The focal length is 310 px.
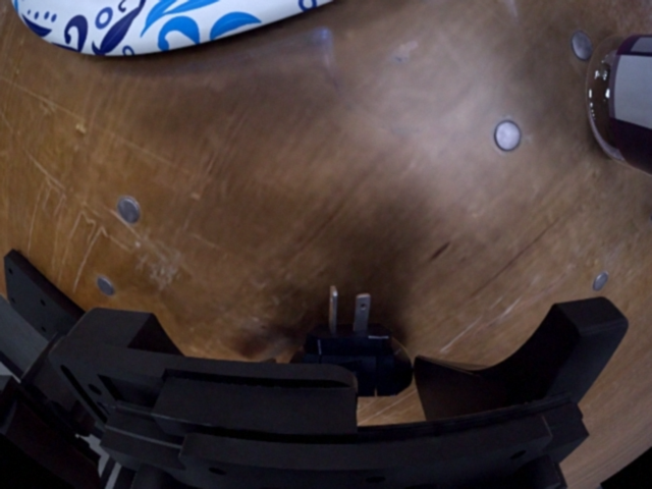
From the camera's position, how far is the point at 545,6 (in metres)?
0.079

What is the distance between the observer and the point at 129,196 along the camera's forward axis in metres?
0.131

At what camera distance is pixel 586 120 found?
0.331 feet

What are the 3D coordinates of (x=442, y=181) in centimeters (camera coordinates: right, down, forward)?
(4.9, -2.6, 12.2)

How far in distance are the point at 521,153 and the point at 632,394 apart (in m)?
0.405

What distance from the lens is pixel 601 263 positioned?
0.136 meters

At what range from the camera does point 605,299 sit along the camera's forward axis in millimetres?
50

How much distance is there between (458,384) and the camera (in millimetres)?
96

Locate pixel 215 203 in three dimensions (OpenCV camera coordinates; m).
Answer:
(-0.049, -0.018, 0.131)

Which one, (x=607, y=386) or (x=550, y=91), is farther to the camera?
(x=607, y=386)

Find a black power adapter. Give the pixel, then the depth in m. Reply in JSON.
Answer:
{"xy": [334, 340], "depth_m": 0.136}

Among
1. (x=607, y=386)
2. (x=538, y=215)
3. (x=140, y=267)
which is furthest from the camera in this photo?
(x=607, y=386)

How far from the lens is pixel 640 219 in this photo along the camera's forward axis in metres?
0.120

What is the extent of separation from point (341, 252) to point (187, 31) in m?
0.111

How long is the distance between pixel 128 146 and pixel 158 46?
5.4 cm

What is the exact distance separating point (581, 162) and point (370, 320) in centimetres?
13.7

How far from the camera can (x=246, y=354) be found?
0.582ft

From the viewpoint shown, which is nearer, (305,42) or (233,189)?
(305,42)
